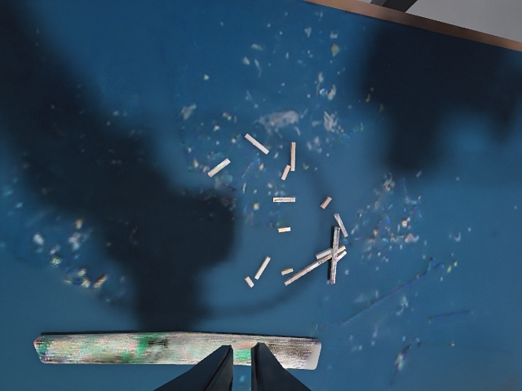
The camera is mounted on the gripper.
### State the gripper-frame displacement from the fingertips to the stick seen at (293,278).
3.9 centimetres to the right, 0.3 centimetres up and 10.6 centimetres forward, gripper frame.

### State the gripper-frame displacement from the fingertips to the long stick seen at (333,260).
7.7 centimetres to the right, 2.2 centimetres up and 10.1 centimetres forward, gripper frame.

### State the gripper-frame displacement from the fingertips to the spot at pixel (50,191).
17.4 centimetres to the left, 8.6 centimetres up and 7.5 centimetres forward, gripper frame.

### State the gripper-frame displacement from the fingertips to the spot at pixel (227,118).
2.2 centimetres to the left, 15.0 centimetres up and 7.3 centimetres forward, gripper frame.

